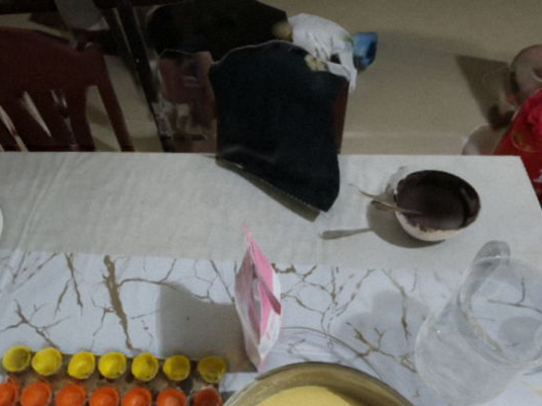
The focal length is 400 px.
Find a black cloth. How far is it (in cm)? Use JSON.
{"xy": [272, 120], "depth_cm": 88.6}
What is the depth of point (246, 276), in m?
0.505
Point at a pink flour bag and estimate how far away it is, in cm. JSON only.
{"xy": [251, 306], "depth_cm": 46.7}
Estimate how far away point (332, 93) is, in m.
0.864
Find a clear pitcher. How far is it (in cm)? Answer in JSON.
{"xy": [488, 310], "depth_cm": 55.2}
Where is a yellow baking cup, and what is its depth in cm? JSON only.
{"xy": [14, 360], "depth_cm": 65.0}
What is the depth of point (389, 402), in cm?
45.4
